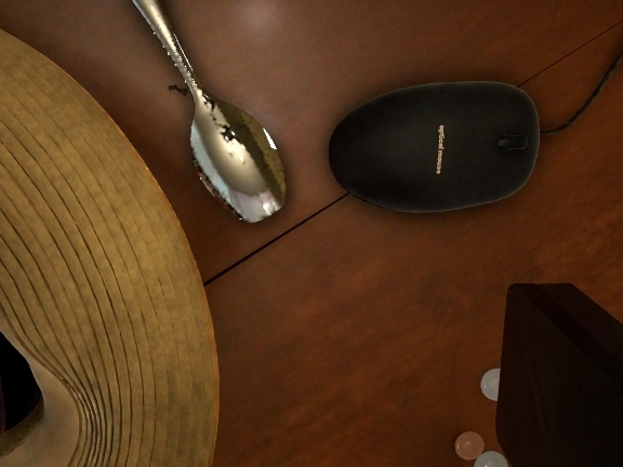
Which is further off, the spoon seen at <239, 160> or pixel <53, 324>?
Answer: spoon seen at <239, 160>
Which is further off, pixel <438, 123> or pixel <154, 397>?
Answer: pixel <438, 123>
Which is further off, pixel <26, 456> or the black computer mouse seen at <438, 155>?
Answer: black computer mouse seen at <438, 155>
